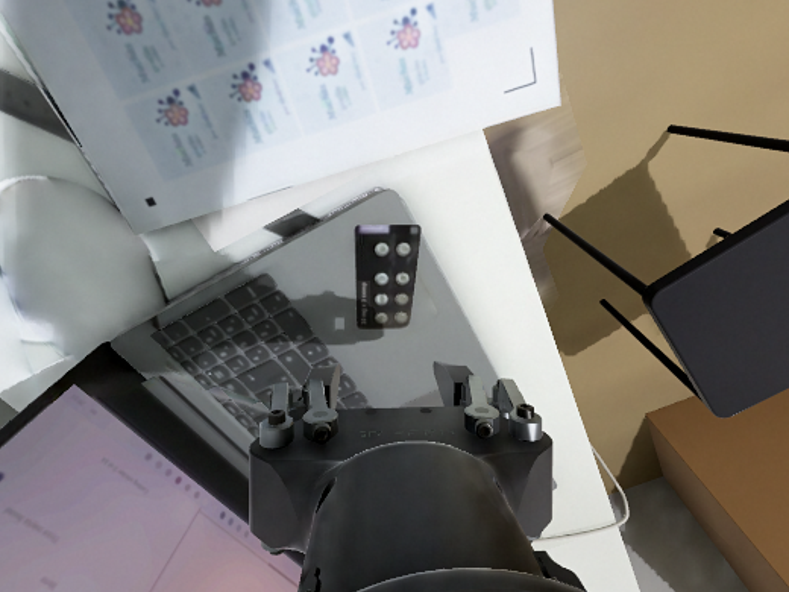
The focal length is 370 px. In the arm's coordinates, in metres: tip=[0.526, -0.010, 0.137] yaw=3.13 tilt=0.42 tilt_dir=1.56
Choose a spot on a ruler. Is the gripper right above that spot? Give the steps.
Ruler: at (28, 96)
Spot straight below the gripper: (384, 316)
Offset right in the image ≈ -0.216 m
Offset up in the image ≈ 0.145 m
Image right, in the arm's axes = (cos(yaw), sin(yaw)) = (cos(3.13), sin(3.13)) = (-1.000, 0.012)
Image up, in the arm's axes = (-sin(yaw), cos(yaw)) = (-0.012, -1.000)
Move = offset right × image right + offset up × image up = -0.216 × (-1.000, 0.012) + 0.145 × (-0.012, -1.000) = (0.214, -0.148) m
Goal = tip + move = (0.526, -0.010) + (0.214, -0.148) = (0.740, -0.158) m
Distance to move = √(0.214² + (-0.148)²) = 0.260 m
Lined up (within 0.02 m)? 0.260 ≥ 0.02, so no
